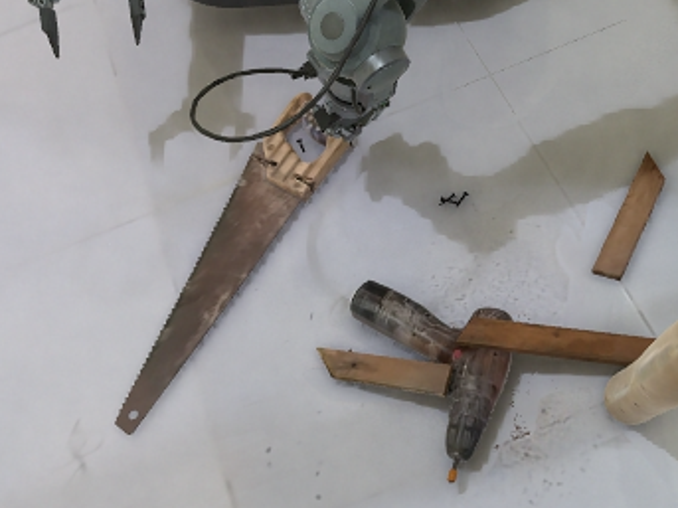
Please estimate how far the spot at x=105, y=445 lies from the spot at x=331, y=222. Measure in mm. 396 mm.
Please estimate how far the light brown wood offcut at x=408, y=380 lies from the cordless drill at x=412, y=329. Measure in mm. 61 mm.
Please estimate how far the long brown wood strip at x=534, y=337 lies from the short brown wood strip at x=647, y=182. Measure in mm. 270 mm.
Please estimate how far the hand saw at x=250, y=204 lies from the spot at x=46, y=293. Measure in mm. 299 mm.
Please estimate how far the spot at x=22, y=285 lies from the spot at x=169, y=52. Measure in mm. 441 mm.
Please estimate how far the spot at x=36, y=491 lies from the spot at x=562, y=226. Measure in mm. 703 mm.
